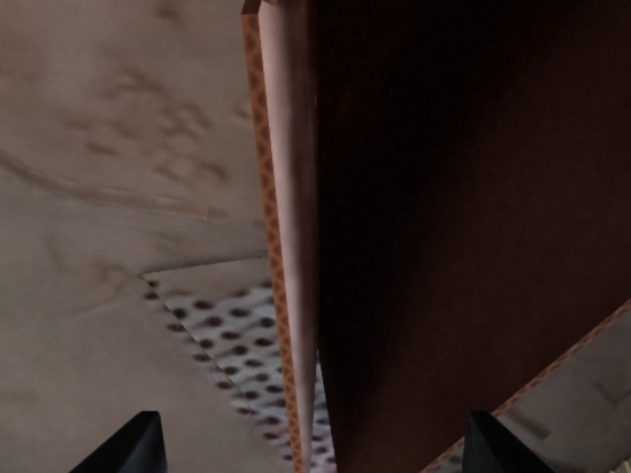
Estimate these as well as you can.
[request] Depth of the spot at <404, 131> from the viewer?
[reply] Approximately 267 mm.
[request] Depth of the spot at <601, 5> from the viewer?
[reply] Approximately 185 mm.
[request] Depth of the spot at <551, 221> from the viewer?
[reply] Approximately 179 mm.
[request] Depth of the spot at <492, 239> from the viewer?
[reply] Approximately 196 mm.
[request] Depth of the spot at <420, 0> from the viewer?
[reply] Approximately 307 mm.
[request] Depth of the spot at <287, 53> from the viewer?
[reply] Approximately 160 mm.
